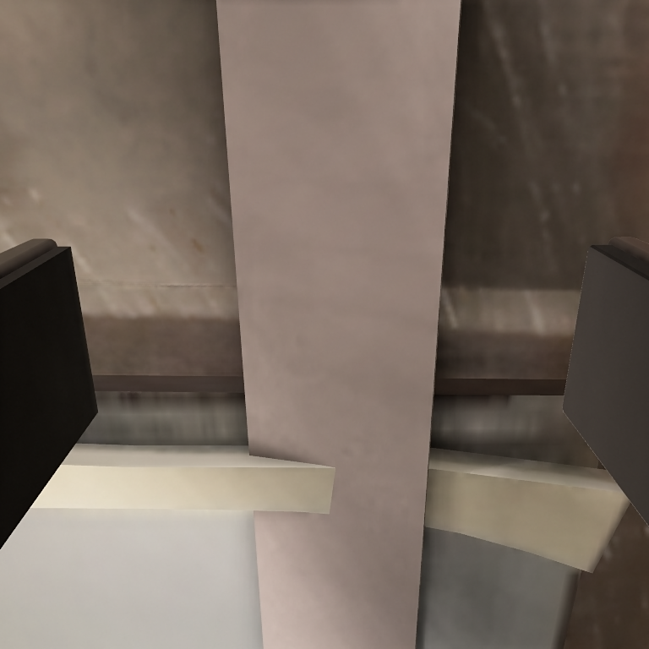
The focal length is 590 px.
* **depth diff the surface at (258, 492) - the surface at (306, 64) (millimetres):** 39
* **farther target (the surface at (372, 51), the surface at (133, 117)):** surface at (133, 117)
* **greater camera distance (the surface at (464, 101), the surface at (133, 332)):** surface at (133, 332)
* **the surface at (38, 155) distance to camera (millimetres):** 151
* **the surface at (258, 492) to the surface at (464, 101) dist (millimetres):** 113
* **the surface at (133, 332) to the surface at (38, 155) straight line (millimetres):** 53
